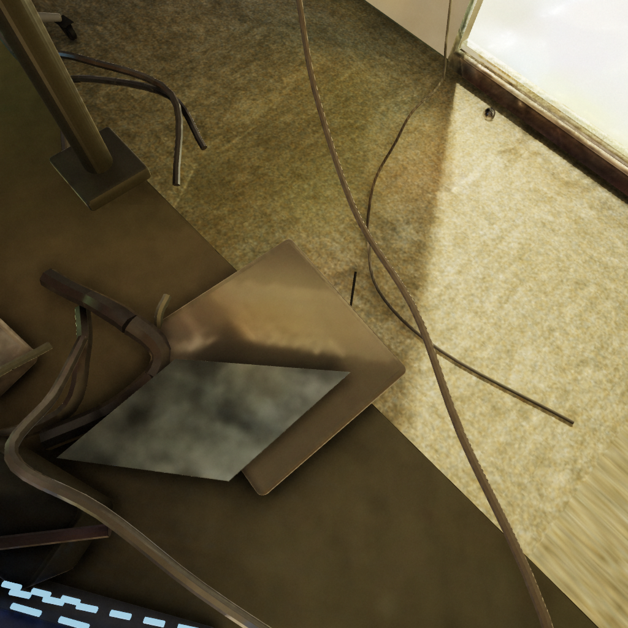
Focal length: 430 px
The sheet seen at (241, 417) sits 259 mm from the camera.
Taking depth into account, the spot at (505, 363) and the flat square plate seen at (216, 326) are 1071 mm apart.
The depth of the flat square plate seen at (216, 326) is 282 mm.
